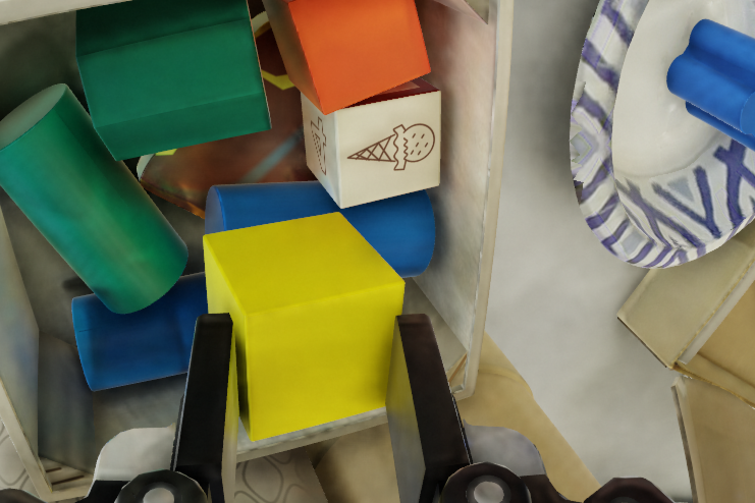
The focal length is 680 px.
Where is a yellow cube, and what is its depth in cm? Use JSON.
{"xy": [292, 305], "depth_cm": 11.0}
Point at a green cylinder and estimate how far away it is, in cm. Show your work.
Pixel: (115, 243)
Endpoints: (13, 110), (156, 300)
Size in pixels = √((156 − 13)² + (300 − 110)²) = 238 px
Actual size ≈ 6.3 cm
Distance = focal length × actual size ÷ size in pixels = 680 × 6.3 ÷ 238 = 18.0 cm
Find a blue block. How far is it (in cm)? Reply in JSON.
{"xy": [716, 77], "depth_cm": 21.2}
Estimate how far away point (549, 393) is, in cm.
31.2
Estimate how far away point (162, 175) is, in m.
0.18
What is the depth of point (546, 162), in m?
0.24
